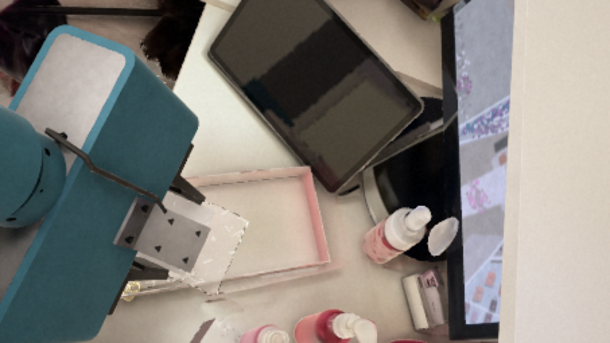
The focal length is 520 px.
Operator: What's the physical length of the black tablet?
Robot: roughly 25.7 centimeters
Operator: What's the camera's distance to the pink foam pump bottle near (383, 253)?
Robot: roughly 62.4 centimeters
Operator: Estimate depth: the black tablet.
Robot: roughly 62.8 centimeters
